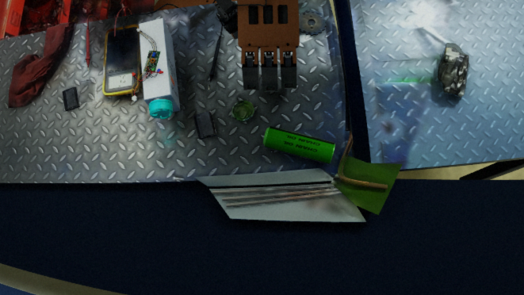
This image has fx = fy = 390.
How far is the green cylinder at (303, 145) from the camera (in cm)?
83.5
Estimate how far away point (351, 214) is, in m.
0.78
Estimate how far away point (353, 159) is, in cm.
78.7
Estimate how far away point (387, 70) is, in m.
0.86
